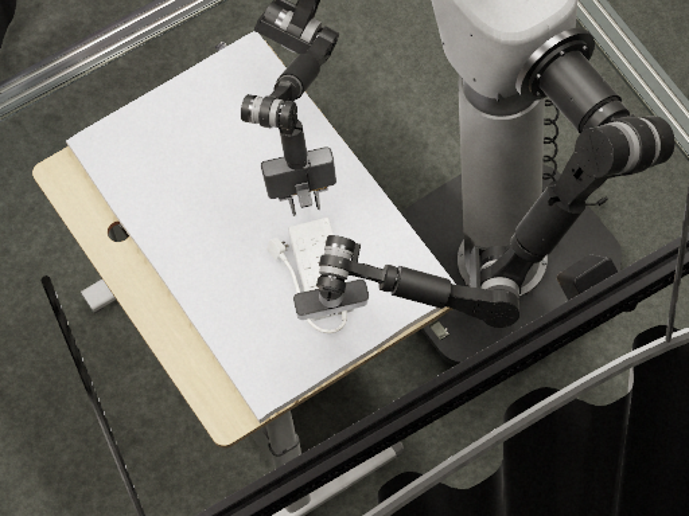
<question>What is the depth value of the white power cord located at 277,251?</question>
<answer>around 4.52 metres</answer>
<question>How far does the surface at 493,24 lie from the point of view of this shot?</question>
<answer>around 4.07 metres</answer>
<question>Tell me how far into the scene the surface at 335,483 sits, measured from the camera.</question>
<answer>around 4.95 metres</answer>
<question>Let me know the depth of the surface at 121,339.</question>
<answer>around 5.20 metres</answer>
